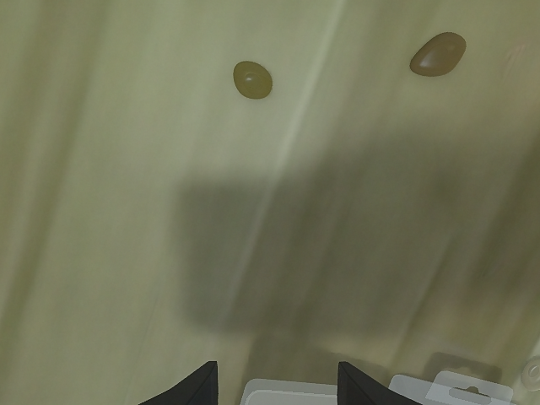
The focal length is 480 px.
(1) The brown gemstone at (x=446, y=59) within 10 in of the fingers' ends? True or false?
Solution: true
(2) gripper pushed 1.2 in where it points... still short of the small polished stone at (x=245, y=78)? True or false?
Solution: true
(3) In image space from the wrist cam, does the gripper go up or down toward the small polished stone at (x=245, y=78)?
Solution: up
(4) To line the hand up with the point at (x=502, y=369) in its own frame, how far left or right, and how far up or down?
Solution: right: 4.1 in and down: 1.6 in
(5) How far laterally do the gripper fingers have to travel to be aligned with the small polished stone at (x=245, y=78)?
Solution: left: 0.5 in
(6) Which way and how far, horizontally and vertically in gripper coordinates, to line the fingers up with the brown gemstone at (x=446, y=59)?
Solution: right: 2.5 in and up: 3.9 in
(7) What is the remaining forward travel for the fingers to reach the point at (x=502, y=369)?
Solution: 2.5 in
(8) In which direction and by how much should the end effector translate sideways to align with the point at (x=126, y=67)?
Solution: left: 2.4 in
